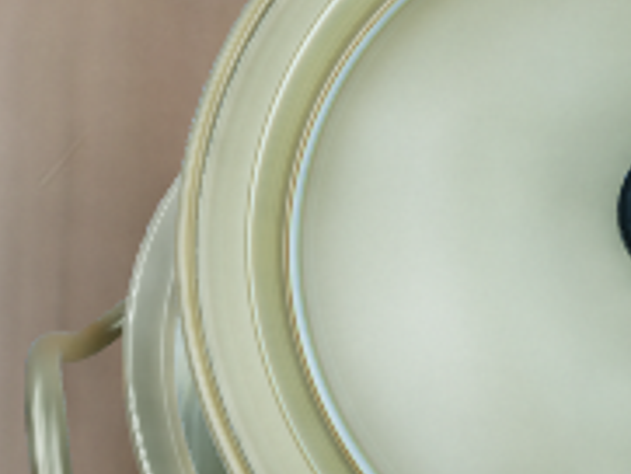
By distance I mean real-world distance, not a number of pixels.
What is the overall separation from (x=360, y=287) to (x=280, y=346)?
16mm

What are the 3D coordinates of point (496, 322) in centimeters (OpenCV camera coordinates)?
(2.7, 1.3, 18.3)

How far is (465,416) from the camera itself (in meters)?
0.182

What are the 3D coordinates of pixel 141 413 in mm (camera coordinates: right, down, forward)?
(-36, 36, 232)

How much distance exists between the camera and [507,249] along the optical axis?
0.186 metres

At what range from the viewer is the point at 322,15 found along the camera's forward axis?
0.203 meters

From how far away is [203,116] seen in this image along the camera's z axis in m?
0.195

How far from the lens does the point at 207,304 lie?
0.618ft

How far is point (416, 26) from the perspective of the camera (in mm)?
206

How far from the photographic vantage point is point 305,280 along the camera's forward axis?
195 mm

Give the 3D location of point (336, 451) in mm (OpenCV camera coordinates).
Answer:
(3, 35, 186)

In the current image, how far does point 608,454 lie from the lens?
0.580 ft

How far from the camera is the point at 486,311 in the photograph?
0.184m
